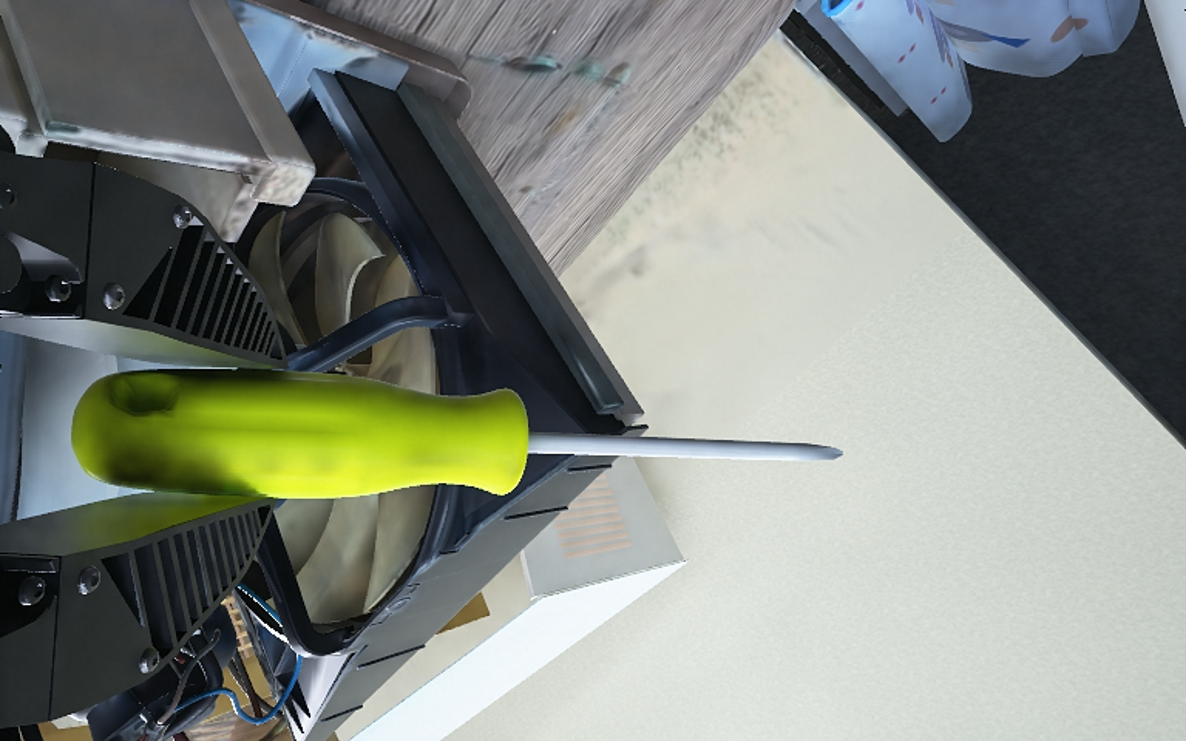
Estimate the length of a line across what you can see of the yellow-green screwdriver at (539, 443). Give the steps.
Actual size ≈ 18.3 cm
Opposite edges: (71, 426), (842, 455)
Size in the image = √((842 - 71)² + (455 - 426)²) = 772 px
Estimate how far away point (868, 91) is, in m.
1.149
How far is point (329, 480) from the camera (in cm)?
17.0
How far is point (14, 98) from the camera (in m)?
0.272
